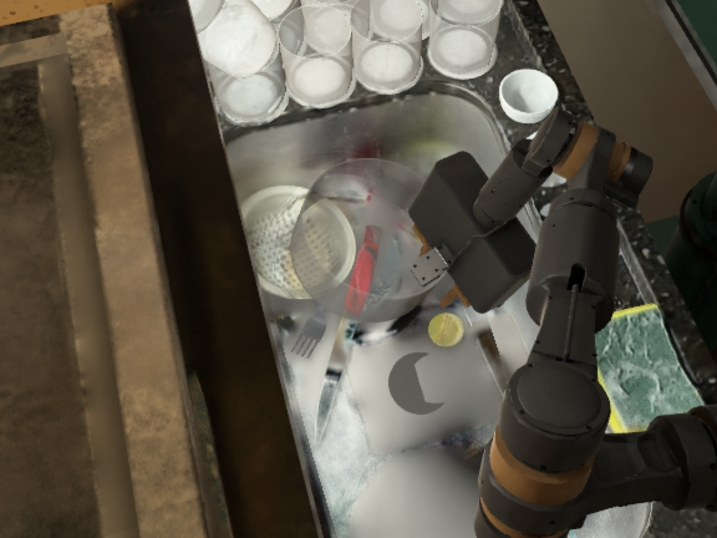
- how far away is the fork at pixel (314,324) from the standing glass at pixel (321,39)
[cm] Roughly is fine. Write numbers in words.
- thirty-three centimetres
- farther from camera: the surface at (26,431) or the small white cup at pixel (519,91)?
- the small white cup at pixel (519,91)
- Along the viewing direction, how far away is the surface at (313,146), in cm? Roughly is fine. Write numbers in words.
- one hundred fourteen centimetres
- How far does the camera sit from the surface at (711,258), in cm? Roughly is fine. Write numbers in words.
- one hundred nineteen centimetres
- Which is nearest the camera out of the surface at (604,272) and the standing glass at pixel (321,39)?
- the surface at (604,272)
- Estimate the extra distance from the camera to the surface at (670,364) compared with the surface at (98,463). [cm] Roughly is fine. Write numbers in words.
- forty-eight centimetres
